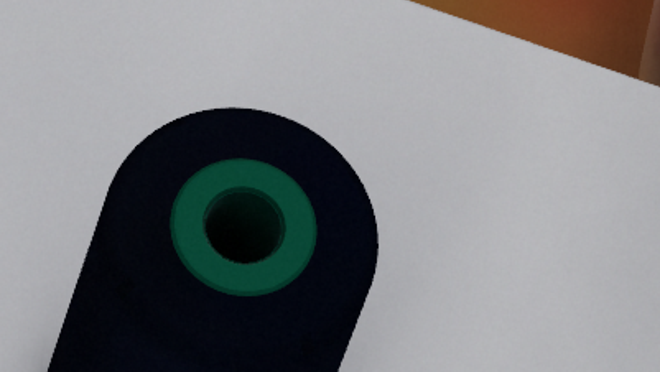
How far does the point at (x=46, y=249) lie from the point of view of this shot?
35.3 inches
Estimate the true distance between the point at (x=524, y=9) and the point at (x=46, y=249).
9.1 inches
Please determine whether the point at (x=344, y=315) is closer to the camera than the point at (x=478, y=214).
yes
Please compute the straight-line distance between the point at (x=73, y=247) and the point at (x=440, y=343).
3.4 inches
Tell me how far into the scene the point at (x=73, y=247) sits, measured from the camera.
35.3 inches
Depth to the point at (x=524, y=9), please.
42.6 inches
